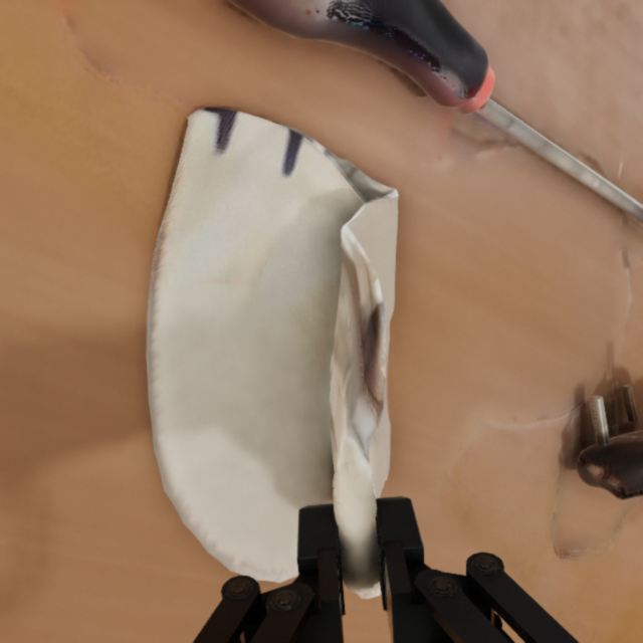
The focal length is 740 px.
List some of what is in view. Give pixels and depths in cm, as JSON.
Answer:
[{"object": "dark brown power cord", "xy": [597, 466], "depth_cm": 28.6}, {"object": "long screwdriver", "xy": [420, 27], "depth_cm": 19.3}]

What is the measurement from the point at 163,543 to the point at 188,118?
0.418 ft

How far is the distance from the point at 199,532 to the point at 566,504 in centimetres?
16.5

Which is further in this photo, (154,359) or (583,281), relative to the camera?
(583,281)

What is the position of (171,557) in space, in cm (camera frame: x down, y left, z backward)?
(7.4, 4.7, -23.0)

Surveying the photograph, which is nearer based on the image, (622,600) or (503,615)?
(503,615)

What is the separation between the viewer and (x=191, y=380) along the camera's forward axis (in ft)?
0.698

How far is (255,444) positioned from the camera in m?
0.227

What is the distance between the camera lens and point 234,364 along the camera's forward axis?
0.710ft

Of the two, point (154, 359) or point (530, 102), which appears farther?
point (530, 102)

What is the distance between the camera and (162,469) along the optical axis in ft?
0.718

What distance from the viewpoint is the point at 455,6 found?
227 mm

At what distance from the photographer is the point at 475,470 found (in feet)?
0.927

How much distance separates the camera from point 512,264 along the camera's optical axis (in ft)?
0.869

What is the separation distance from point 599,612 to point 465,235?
0.677 feet

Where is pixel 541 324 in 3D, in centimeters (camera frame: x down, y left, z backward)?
(0.1, -8.3, -27.9)

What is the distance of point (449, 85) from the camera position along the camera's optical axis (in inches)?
8.16
